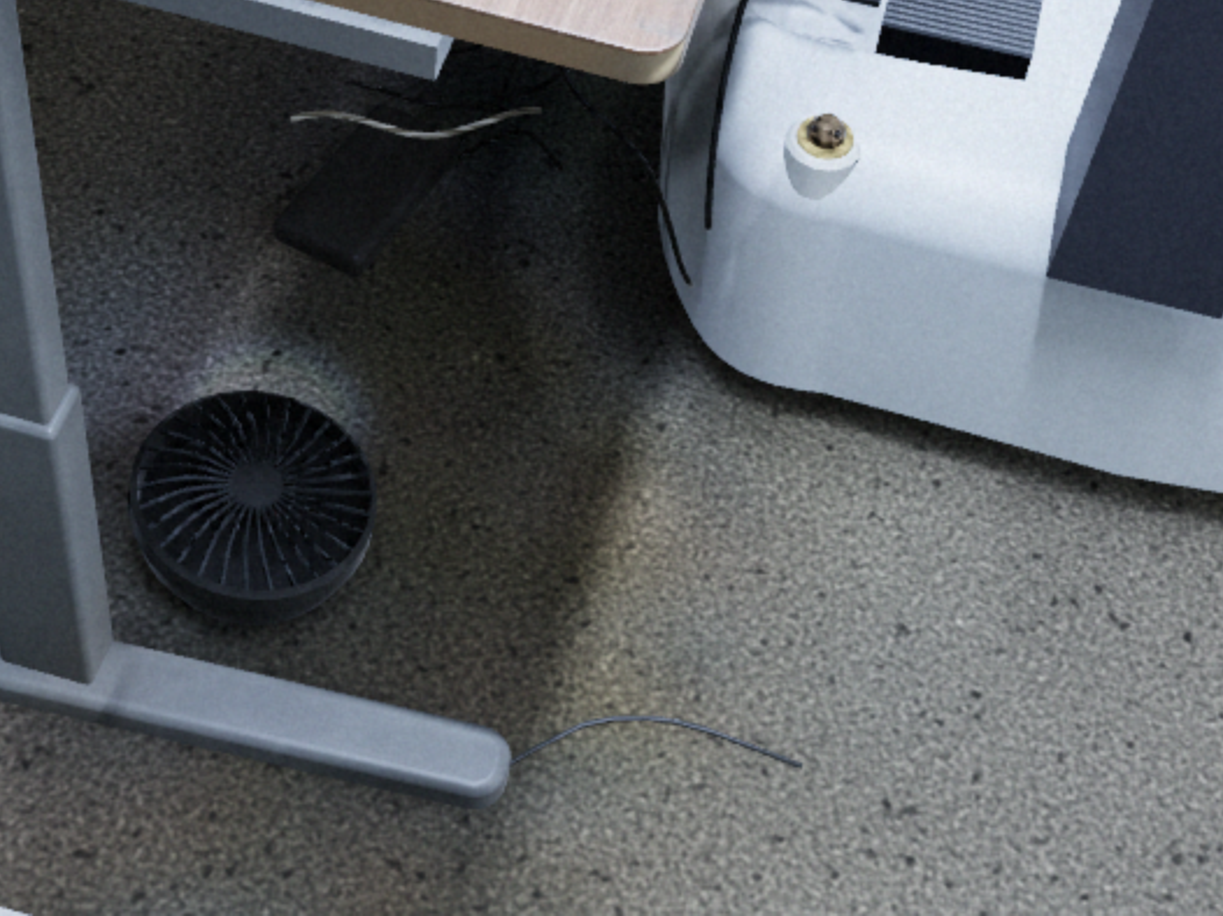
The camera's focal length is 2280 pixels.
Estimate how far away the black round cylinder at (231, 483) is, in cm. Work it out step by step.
Physical size ≈ 21.2 cm
Edges: (165, 417), (337, 589)
Apparent size = √((337 − 165)² + (589 − 417)²) = 243 px
Depth = focal length × physical size ÷ apparent size = 2280 × 21.2 ÷ 243 = 198.9 cm
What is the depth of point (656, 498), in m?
2.054
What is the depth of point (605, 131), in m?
2.331
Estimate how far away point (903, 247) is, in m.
1.888
